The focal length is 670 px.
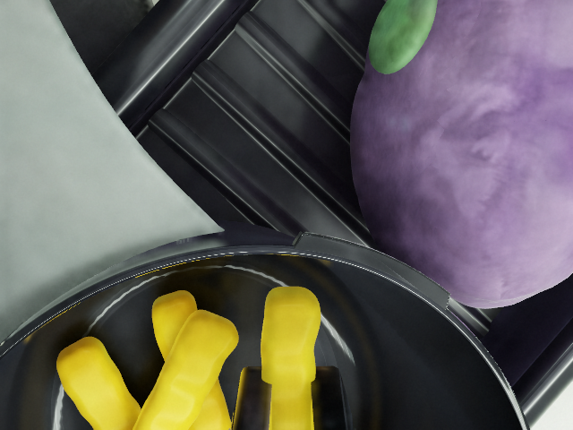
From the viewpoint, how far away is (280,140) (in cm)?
18.6

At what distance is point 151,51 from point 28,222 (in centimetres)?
5.8

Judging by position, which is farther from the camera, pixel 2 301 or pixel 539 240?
pixel 539 240

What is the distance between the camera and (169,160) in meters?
0.182

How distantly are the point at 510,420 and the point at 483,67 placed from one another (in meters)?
0.069

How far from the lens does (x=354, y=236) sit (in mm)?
196

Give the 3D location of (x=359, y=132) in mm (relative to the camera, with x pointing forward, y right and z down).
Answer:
(159, 17, -20)

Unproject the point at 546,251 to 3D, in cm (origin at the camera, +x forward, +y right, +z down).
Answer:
(14.1, 5.5, 0.8)

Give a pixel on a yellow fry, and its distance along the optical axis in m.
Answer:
[178, 412], 0.166 m

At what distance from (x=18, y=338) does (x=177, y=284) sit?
86 millimetres

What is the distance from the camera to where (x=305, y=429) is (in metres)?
0.144

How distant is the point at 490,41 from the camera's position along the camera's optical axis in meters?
0.135

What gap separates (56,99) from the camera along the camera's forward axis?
106mm

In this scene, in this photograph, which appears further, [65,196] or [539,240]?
[539,240]

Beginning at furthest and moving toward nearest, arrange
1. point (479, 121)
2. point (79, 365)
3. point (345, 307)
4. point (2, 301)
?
point (345, 307), point (79, 365), point (479, 121), point (2, 301)

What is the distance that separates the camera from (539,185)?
0.440 feet

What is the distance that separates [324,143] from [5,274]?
0.105 m

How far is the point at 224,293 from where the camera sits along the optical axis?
7.45 inches
